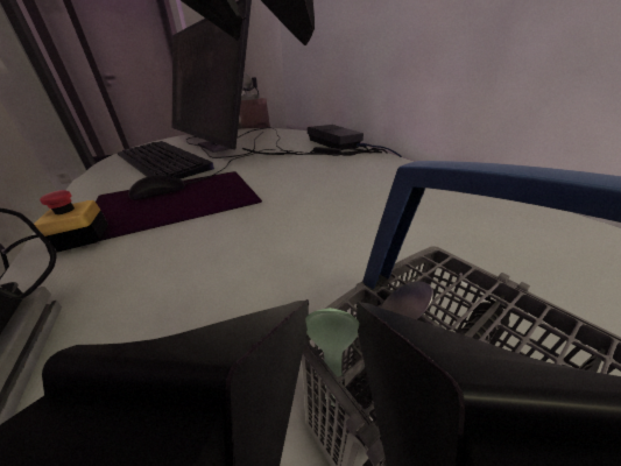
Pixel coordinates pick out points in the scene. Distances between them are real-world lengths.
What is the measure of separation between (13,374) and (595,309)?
63.9 cm

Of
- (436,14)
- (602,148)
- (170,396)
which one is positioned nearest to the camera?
(170,396)

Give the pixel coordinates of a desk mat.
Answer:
(196, 204)

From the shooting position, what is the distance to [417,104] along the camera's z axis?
0.77 metres

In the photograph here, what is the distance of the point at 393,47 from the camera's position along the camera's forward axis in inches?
31.43

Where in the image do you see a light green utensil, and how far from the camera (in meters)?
[323,324], 0.112 meters

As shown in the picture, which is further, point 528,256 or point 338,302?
point 528,256

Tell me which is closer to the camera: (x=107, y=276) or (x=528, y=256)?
(x=107, y=276)

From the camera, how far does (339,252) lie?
1.317ft

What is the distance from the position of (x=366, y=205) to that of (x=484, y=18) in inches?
20.20

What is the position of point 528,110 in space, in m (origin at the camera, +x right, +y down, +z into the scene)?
(0.472, -0.268, 0.543)

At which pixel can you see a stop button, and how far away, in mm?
(76,219), 391 mm

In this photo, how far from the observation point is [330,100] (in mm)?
1184

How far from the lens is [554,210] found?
517 mm

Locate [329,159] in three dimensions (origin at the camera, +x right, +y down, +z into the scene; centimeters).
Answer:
(6.1, -25.9, 84.4)

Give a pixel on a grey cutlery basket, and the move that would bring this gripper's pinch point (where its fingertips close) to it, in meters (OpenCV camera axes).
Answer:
(564, 190), offset (0.070, -0.049, -0.032)

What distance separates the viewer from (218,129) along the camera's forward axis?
782mm

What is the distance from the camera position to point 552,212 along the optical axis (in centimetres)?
50.9

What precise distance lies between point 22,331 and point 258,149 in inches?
33.61

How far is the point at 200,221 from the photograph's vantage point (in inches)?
19.18

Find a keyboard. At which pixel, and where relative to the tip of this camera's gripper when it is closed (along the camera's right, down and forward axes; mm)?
(149, 159), offset (-561, -289, 694)
